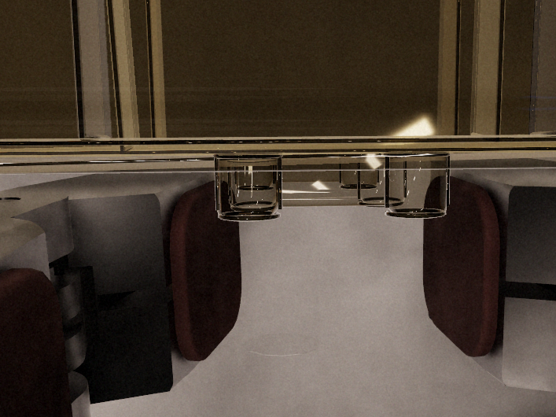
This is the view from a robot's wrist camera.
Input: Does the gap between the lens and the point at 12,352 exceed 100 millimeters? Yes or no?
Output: No.
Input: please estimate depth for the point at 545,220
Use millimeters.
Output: 105
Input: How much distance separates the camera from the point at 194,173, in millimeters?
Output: 134
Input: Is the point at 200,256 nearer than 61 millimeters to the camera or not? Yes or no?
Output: No.
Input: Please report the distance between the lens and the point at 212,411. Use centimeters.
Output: 19.3
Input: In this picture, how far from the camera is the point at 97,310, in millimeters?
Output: 110
